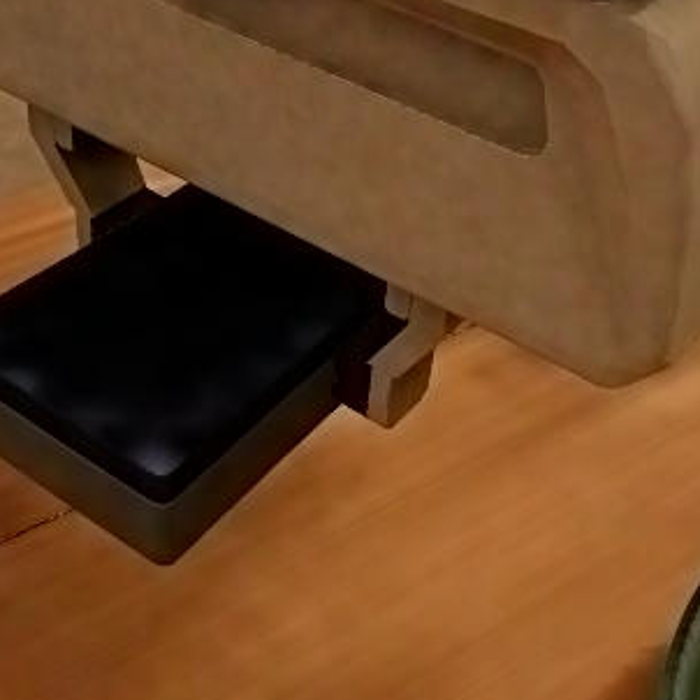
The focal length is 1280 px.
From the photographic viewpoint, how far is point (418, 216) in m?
0.224

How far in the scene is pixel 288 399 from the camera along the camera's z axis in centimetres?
26.4

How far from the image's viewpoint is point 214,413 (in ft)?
0.805

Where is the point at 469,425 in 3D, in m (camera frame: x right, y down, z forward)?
(0.037, 0.023, 0.397)

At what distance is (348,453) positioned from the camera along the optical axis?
1.259 ft

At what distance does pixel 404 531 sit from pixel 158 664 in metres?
0.081

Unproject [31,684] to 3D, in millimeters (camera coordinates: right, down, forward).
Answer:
(-79, 83, 313)

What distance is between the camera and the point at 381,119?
0.715 ft

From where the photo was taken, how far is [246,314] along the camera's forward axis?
10.58 inches

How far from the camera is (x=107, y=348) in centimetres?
25.7

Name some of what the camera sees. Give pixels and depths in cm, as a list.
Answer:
- dark rectangular block (225,344): 26.1 cm

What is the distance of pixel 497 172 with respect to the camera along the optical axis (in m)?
0.209

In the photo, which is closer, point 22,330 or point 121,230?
point 22,330

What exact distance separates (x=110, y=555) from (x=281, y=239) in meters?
0.111

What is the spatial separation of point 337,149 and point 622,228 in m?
0.057

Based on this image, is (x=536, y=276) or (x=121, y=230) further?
(x=121, y=230)

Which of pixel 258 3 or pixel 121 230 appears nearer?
pixel 258 3
